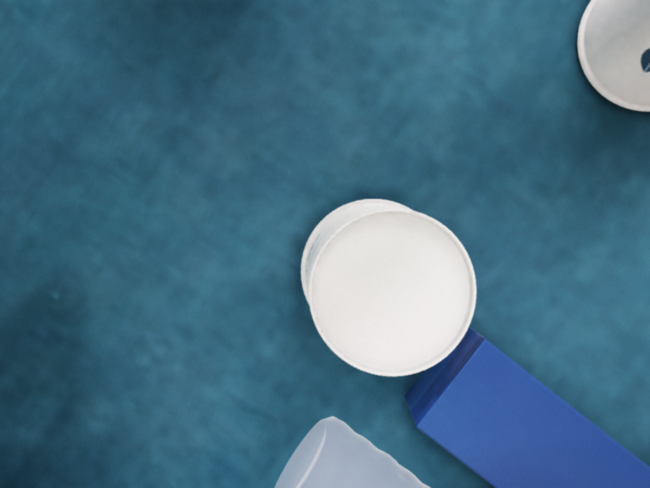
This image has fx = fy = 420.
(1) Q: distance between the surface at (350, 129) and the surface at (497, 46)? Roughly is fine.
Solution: I get 0.09m.
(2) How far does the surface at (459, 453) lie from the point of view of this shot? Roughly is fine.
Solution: 0.19m or so.
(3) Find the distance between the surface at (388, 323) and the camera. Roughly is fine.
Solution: The depth is 0.14m.
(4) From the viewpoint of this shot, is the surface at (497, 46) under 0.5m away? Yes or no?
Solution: yes
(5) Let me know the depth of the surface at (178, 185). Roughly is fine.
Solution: 0.24m, roughly.
